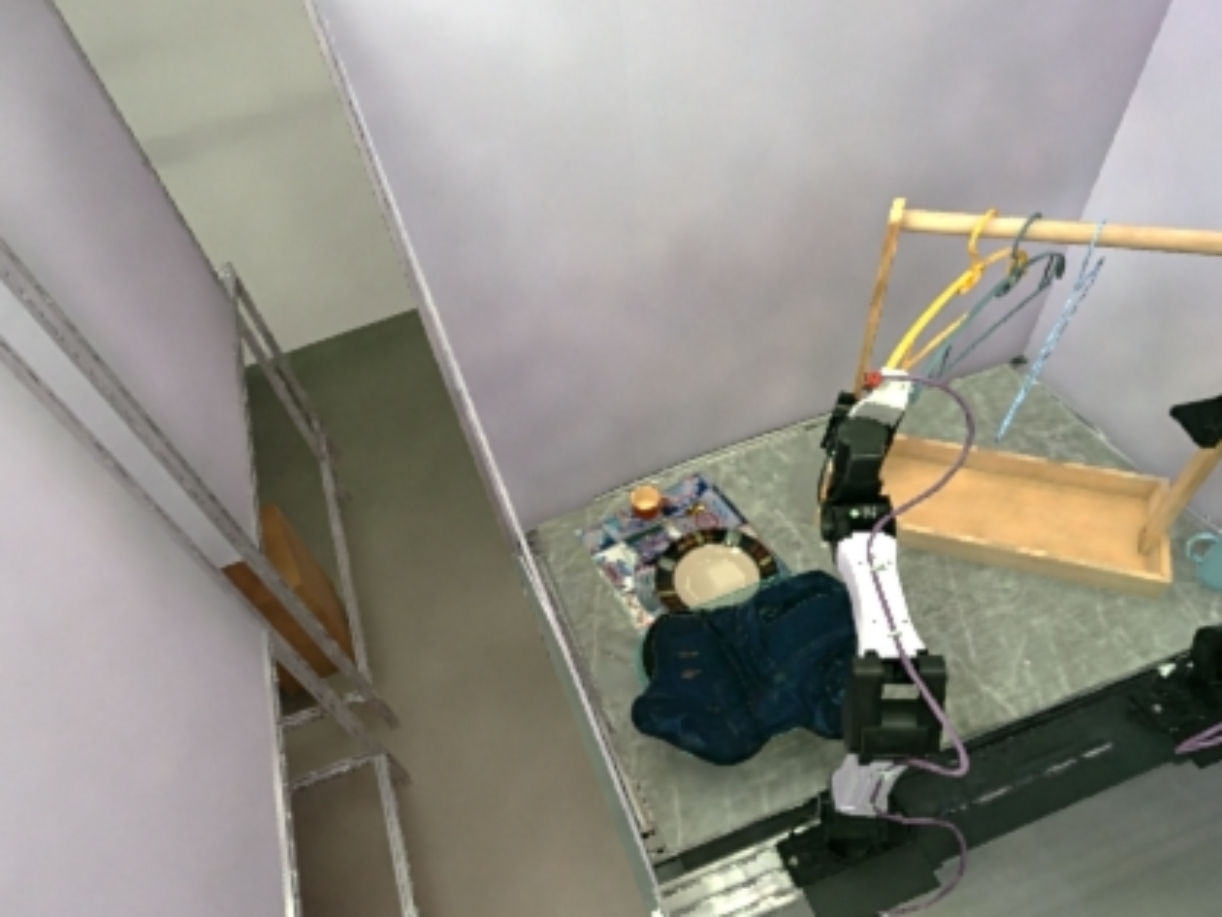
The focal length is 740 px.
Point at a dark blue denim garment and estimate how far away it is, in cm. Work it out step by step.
Pixel: (717, 729)
Opposite edges: (654, 636), (719, 765)
Apparent span = sqrt((719 - 654)**2 + (765 - 636)**2) = 144 px
True span ~ 22.9 cm
Depth = focal length * true span / apparent span = 740 * 22.9 / 144 = 117.7 cm
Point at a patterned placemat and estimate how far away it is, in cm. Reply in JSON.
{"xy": [635, 595], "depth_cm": 142.2}
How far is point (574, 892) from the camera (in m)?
2.003
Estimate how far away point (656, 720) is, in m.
1.124
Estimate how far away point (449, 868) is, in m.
2.090
